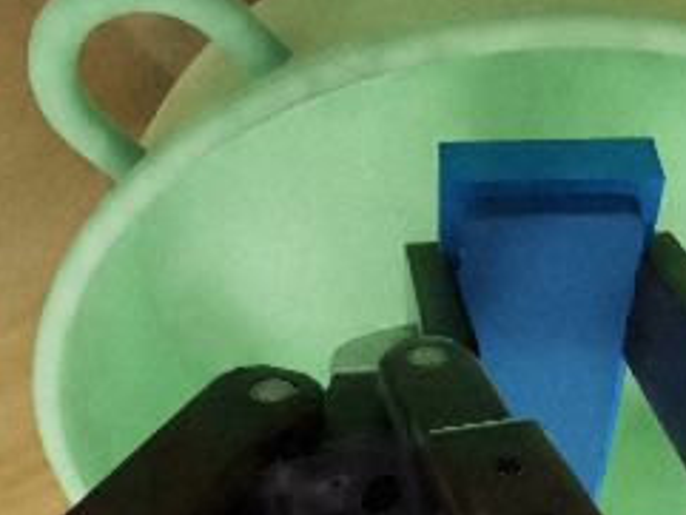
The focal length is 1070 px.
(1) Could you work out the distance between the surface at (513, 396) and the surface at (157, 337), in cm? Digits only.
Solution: 8
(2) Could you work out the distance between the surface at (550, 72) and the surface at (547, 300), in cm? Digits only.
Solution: 5
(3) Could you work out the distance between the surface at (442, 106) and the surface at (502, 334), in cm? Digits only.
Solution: 5
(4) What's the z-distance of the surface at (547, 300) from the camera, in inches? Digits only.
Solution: 6
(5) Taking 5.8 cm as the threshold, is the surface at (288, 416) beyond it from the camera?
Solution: yes
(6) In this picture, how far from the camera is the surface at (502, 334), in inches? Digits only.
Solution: 7
